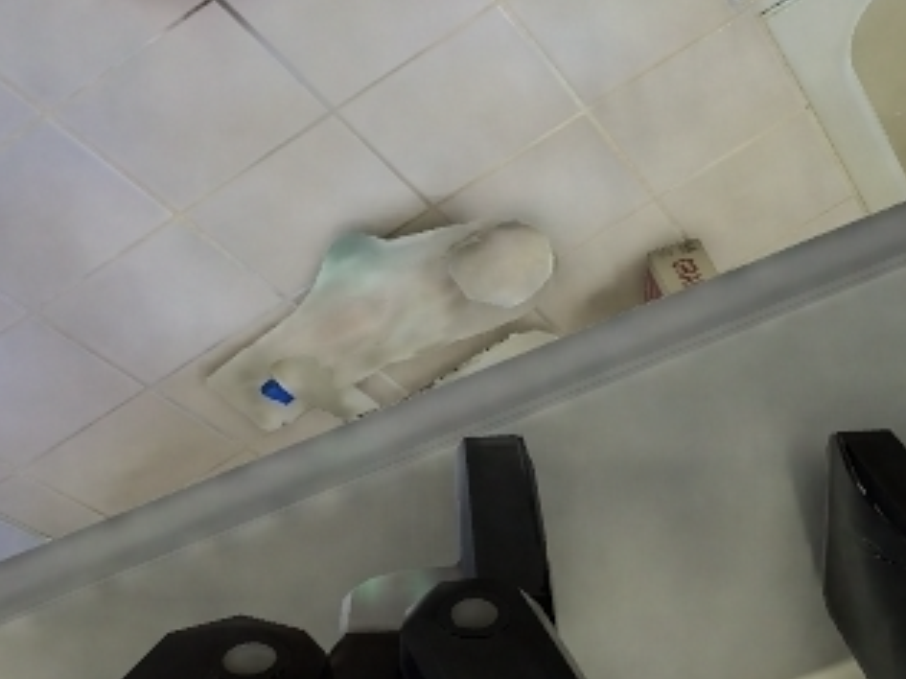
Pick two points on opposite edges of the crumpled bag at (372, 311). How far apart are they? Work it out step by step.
True span ≈ 23.1 cm
Edges: (231, 402), (520, 218)
Apparent span = √((520 − 231)² + (402 − 218)²) = 343 px
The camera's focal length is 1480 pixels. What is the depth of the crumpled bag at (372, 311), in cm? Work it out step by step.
Depth = focal length × true span ÷ apparent span = 1480 × 23.1 ÷ 343 = 99.7 cm
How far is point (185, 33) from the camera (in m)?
0.759
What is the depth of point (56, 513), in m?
1.036
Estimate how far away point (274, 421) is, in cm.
101.7
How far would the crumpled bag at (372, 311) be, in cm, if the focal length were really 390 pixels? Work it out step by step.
Depth = focal length × true span ÷ apparent span = 390 × 23.1 ÷ 343 = 26.3 cm
